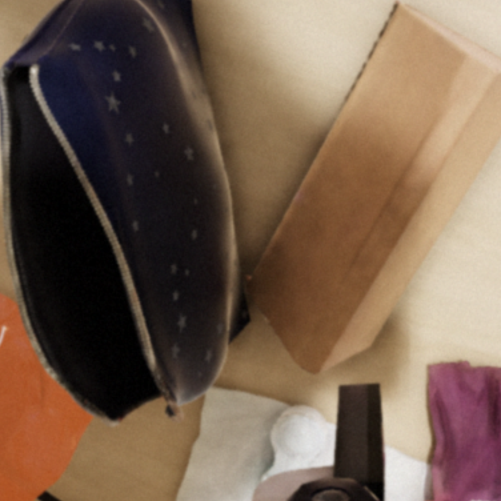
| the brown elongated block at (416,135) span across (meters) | 0.07 |
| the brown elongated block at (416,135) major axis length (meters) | 0.16 |
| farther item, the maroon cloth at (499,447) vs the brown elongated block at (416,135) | maroon cloth |
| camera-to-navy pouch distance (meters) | 0.44 |
